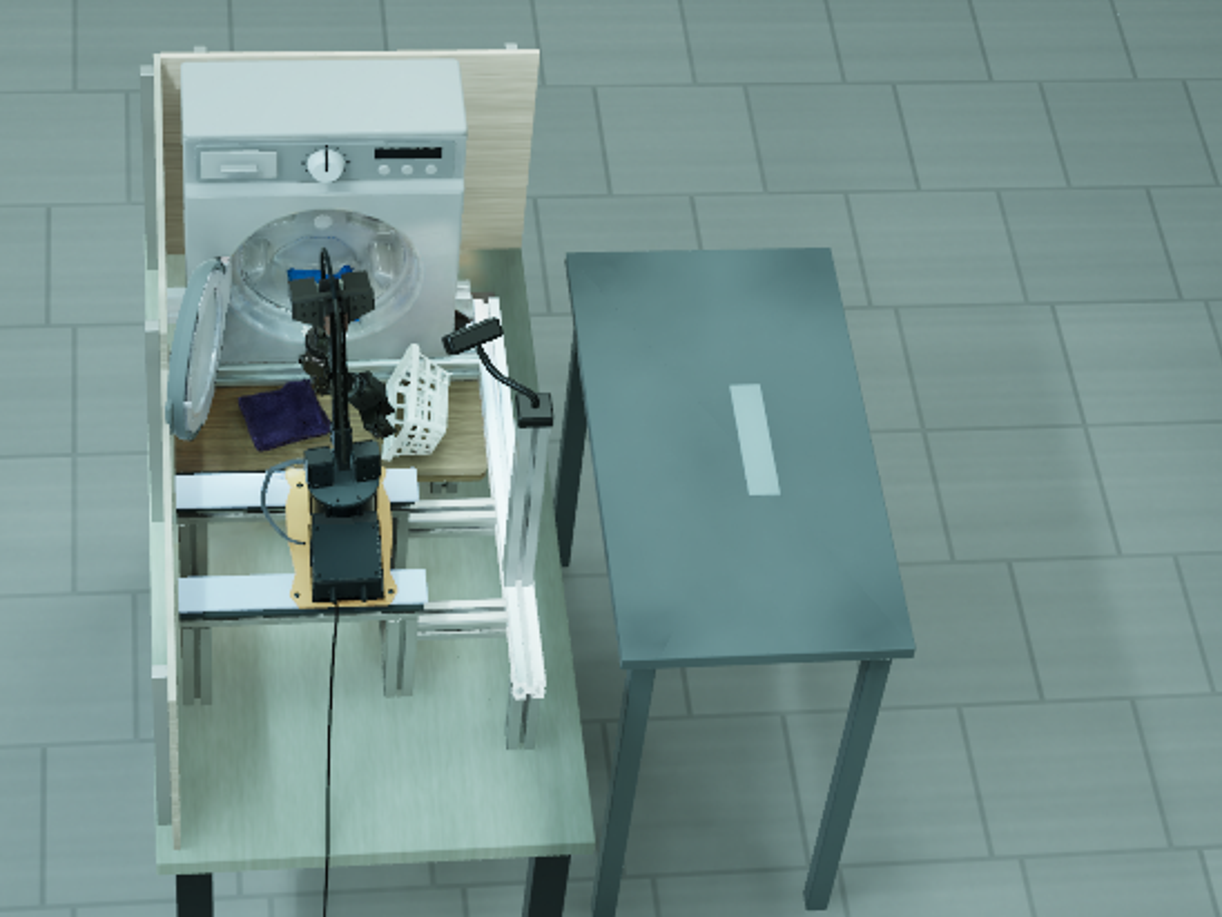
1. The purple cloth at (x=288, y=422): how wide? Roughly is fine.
Probably around 0.1 m.
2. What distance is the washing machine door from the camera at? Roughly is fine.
4.1 m, roughly.
